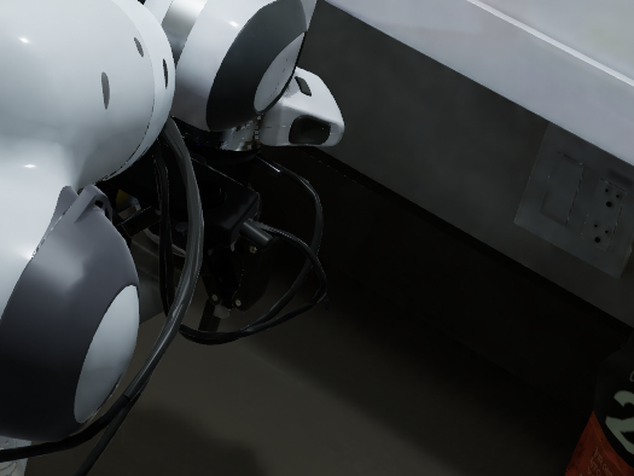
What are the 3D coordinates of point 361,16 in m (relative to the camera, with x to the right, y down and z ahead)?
(0.033, -0.166, 1.549)

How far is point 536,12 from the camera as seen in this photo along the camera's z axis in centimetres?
146.3

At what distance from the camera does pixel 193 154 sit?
4.574 feet

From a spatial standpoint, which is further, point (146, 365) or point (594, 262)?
point (594, 262)

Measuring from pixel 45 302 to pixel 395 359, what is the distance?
1.07 meters

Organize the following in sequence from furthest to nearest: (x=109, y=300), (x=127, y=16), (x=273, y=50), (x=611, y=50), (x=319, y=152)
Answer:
(x=319, y=152) > (x=611, y=50) > (x=273, y=50) > (x=127, y=16) > (x=109, y=300)

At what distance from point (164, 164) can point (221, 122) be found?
5.0cm

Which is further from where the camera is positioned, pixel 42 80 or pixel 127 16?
pixel 127 16

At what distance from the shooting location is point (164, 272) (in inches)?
53.90

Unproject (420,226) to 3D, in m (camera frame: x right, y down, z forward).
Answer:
(0.100, -0.011, 1.989)

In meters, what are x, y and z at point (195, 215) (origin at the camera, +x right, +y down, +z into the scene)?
(-0.061, -0.011, 1.032)

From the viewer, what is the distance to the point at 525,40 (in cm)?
146.9

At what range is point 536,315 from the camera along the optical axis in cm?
194.2

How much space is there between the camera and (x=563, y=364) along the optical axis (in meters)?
1.94

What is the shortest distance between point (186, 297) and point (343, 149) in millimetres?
1066

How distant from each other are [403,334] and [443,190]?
144 mm

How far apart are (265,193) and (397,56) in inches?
8.87

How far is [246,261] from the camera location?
4.814ft

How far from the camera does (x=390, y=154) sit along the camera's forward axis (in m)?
2.01

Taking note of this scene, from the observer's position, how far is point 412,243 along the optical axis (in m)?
2.00

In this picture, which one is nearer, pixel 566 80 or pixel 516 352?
pixel 566 80

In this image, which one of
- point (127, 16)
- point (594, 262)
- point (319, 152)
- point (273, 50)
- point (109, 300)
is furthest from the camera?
point (319, 152)

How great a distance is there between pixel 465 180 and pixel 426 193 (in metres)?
0.05
